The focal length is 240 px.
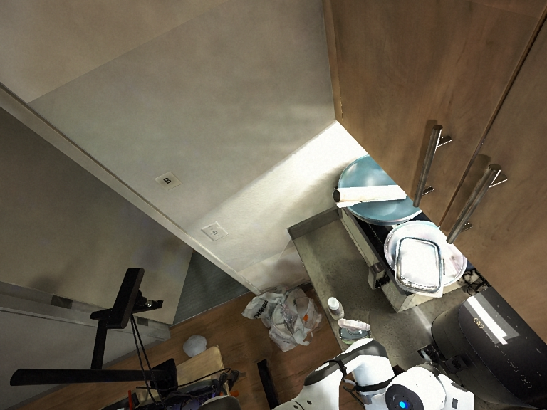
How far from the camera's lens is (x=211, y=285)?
7.254 feet

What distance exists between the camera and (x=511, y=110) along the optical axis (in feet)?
0.867

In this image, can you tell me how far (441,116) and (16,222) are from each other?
172.4 centimetres

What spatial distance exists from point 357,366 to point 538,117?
1.962ft

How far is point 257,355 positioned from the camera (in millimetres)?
1787

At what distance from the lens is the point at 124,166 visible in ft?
2.229

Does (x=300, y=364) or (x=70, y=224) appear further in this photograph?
(x=300, y=364)

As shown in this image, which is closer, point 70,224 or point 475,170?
point 475,170

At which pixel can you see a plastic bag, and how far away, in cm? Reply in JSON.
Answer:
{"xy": [296, 317], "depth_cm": 151.5}

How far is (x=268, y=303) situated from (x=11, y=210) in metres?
1.487

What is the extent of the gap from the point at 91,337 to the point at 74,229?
74.5 centimetres

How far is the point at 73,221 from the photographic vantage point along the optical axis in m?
1.419

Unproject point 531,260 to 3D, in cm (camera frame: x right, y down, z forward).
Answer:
(34.9, 7.5, 32.6)

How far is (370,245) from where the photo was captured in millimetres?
845

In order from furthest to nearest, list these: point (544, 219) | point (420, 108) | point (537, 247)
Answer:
1. point (420, 108)
2. point (537, 247)
3. point (544, 219)

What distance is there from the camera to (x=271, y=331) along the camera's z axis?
152.9 centimetres

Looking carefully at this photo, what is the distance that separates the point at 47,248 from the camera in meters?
1.285

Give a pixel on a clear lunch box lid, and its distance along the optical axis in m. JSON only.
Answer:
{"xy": [428, 265], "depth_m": 0.736}

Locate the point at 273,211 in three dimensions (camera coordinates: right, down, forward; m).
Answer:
(-0.002, 0.026, 1.046)
